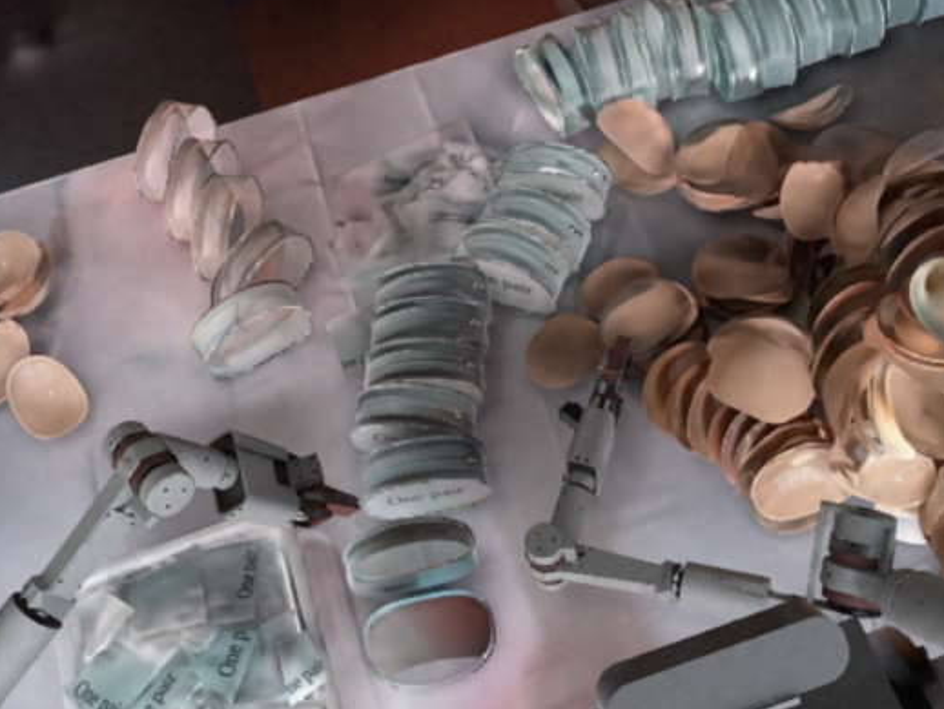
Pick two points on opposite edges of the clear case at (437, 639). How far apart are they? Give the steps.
Real size ≈ 16.4 cm
Edges: (366, 655), (495, 626)
Apparent size = √((495 - 366)² + (655 - 626)²) = 132 px
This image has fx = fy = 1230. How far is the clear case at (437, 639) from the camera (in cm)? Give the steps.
Depth = focal length × real size / apparent size = 1230 × 16.4 / 132 = 152.8 cm
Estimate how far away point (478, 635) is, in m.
1.534
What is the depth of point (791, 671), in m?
0.750
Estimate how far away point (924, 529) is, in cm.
151.7
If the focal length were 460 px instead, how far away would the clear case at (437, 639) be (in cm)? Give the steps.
Depth = focal length × real size / apparent size = 460 × 16.4 / 132 = 57.2 cm
